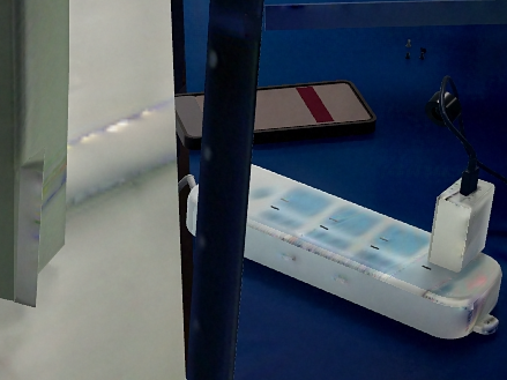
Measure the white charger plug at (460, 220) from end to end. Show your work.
Real size ≈ 8.2 cm
Endpoints: (452, 269), (471, 158)
Apparent size = sqrt((471 - 452)^2 + (269 - 158)^2) = 113 px
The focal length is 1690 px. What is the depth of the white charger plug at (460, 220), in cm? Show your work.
Distance = focal length * real size / apparent size = 1690 * 8.2 / 113 = 122.6 cm
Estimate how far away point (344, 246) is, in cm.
121.5
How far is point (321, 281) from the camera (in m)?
1.218
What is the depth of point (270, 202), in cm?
126.2
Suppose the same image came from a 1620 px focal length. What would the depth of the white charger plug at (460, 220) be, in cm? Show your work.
Distance = focal length * real size / apparent size = 1620 * 8.2 / 113 = 117.6 cm
